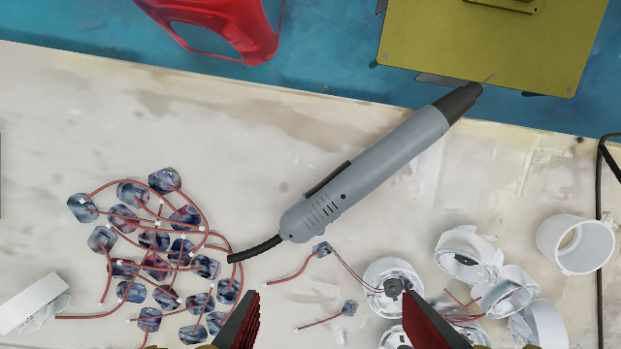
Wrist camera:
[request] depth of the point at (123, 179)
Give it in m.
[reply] I'd estimate 0.254 m.
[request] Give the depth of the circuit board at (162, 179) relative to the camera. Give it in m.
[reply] Estimated at 0.259 m.
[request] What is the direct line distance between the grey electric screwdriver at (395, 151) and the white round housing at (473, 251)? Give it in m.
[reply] 0.107 m or so.
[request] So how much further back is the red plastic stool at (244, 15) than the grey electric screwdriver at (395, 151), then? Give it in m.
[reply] The red plastic stool at (244, 15) is 0.377 m farther back.
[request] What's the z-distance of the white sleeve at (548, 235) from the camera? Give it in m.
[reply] Roughly 0.263 m from the viewpoint.
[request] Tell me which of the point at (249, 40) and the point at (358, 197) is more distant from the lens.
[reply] The point at (249, 40), I'd say.
